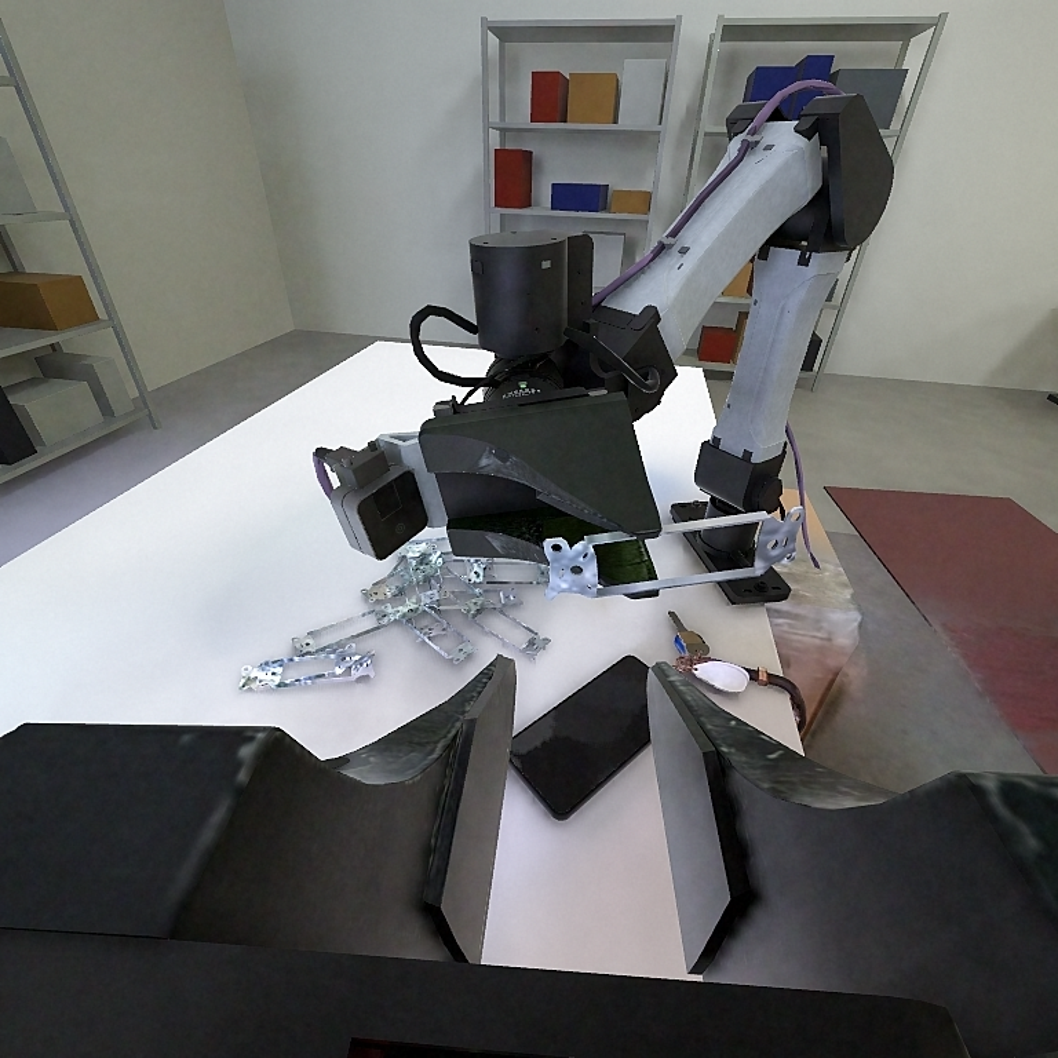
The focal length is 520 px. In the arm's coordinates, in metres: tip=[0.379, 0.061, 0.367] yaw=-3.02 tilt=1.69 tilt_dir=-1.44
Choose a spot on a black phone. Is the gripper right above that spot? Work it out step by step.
Black phone: pixel (542, 755)
Where the gripper would land: (538, 998)
Error right in the picture: about -0.006 m
Error up in the picture: about 0.148 m
Picture right, in the arm's axes = (cos(yaw), sin(yaw)) = (cos(-3.02), sin(-3.02)) = (-0.993, -0.121)
Picture up, in the arm's axes = (-sin(yaw), cos(yaw)) = (0.121, -0.993)
Move = error right * picture right + error up * picture up = -0.006 * (-0.993, -0.121) + 0.148 * (0.121, -0.993) = (0.024, -0.146) m
Goal = tip + move = (0.379, 0.061) + (0.024, -0.146) = (0.403, -0.085) m
Length of the move = sqrt(0.024^2 + (-0.146)^2) = 0.148 m
Lined up (within 0.02 m)? 0.148 >= 0.02, so no
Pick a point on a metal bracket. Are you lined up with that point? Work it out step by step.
Metal bracket: pixel (577, 583)
Where the gripper would land: (538, 998)
Error right in the picture: about 0.003 m
Error up in the picture: about 0.070 m
Picture right, in the arm's axes = (cos(yaw), sin(yaw)) = (cos(-3.02), sin(-3.02)) = (-0.993, -0.121)
Picture up, in the arm's axes = (-sin(yaw), cos(yaw)) = (0.121, -0.993)
Move = error right * picture right + error up * picture up = 0.003 * (-0.993, -0.121) + 0.070 * (0.121, -0.993) = (0.005, -0.070) m
Goal = tip + move = (0.379, 0.061) + (0.005, -0.070) = (0.384, -0.009) m
Length of the move = sqrt(0.005^2 + (-0.070)^2) = 0.070 m
Lined up (within 0.02 m)? 0.070 >= 0.02, so no
